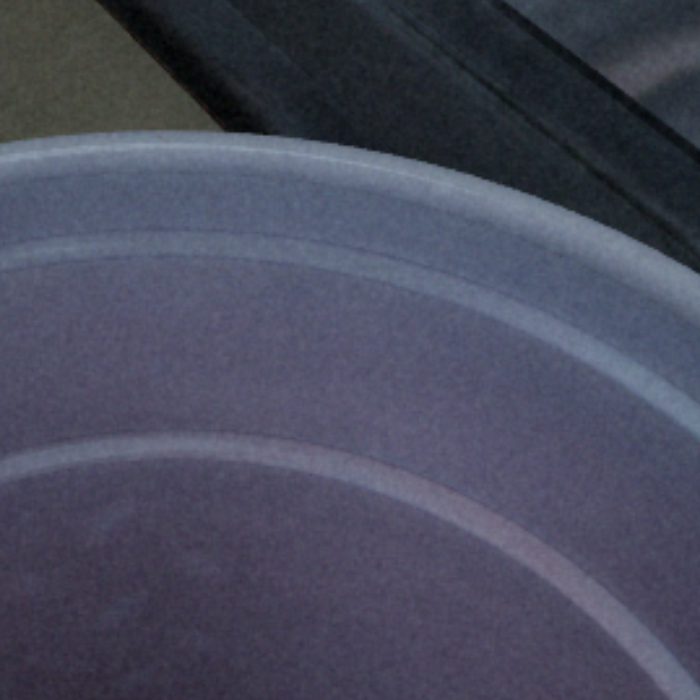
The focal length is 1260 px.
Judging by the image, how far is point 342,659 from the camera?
0.385 ft

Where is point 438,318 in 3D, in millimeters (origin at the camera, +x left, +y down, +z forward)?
(-6, -2, 86)

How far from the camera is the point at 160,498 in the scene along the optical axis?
103mm

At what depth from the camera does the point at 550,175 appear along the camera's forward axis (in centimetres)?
28.9

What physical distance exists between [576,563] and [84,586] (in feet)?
0.144

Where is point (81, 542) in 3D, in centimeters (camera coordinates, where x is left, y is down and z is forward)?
(2.3, 1.7, 10.5)

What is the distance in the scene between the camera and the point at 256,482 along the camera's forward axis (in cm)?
10.2

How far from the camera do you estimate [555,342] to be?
0.083m

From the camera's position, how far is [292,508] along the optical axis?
4.07 inches

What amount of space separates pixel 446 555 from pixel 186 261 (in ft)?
0.106

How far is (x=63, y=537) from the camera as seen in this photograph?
104 millimetres

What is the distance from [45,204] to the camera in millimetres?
83

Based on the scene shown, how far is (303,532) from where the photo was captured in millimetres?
105

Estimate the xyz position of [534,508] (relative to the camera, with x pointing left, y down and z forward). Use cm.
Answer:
(-1.4, 1.2, 9.4)
